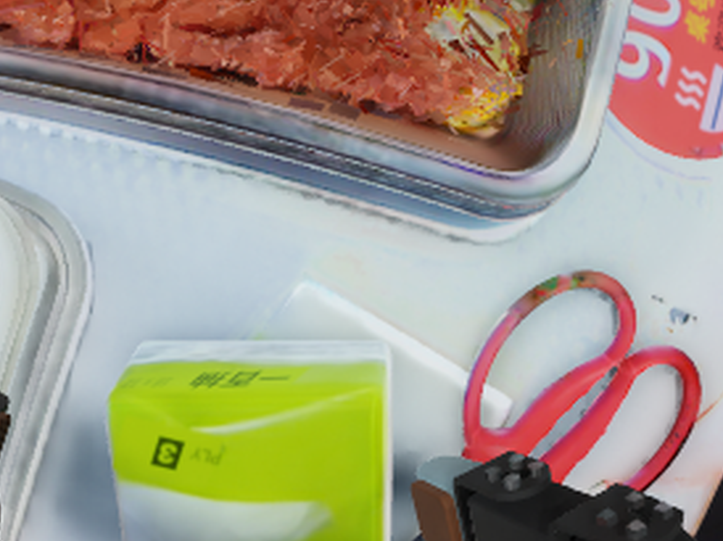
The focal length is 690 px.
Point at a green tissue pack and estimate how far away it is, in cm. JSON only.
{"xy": [273, 502], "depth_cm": 23.1}
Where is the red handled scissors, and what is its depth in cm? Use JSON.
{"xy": [592, 431], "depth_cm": 26.0}
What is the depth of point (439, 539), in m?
0.171
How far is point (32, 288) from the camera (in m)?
0.206
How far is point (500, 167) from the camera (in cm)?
21.5
